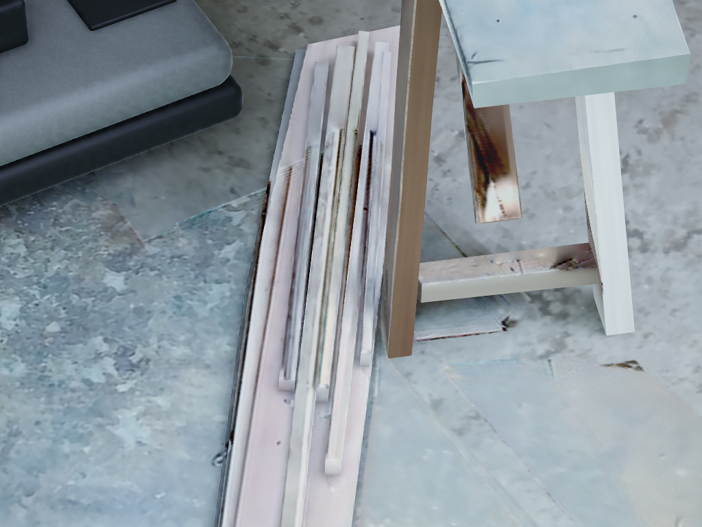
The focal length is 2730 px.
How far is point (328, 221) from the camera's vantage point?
410.5 centimetres

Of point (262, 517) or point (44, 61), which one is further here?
point (44, 61)

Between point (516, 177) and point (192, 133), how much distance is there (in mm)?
568

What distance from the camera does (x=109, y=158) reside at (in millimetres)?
4177

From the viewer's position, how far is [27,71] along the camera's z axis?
4.126m

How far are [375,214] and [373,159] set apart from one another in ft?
0.403

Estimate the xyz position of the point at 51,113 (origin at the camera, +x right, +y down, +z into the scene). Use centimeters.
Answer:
(-44.9, -22.4, 407.8)

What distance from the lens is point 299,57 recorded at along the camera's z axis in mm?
4422

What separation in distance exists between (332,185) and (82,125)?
39.1 cm

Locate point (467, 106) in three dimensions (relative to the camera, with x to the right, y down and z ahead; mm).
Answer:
(169, -228, 3947)

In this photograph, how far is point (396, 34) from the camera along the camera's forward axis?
444.3 cm

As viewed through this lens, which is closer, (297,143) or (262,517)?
(262,517)

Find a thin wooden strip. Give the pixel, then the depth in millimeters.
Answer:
[333,184], 4161 millimeters

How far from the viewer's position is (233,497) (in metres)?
3.772

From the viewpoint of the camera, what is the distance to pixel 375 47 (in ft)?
14.372

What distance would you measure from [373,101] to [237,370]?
568 mm

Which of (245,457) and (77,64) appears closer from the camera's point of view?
(245,457)

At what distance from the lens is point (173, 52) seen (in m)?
4.159
